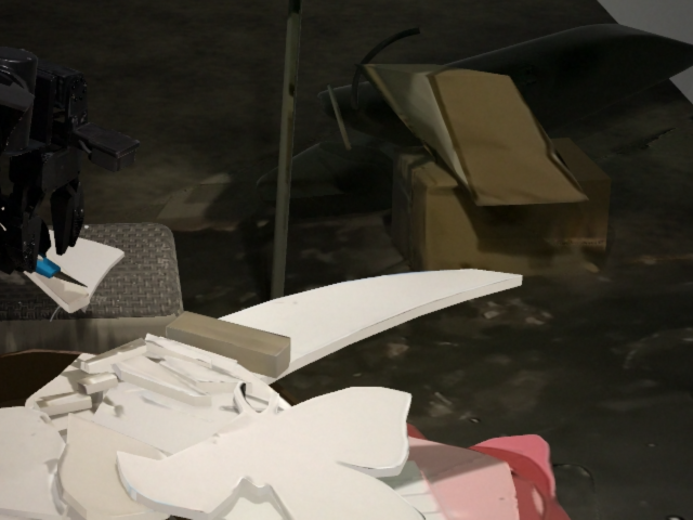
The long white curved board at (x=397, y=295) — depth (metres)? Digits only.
2.57
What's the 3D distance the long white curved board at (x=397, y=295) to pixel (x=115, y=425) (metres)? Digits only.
0.54
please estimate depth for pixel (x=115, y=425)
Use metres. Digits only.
2.17
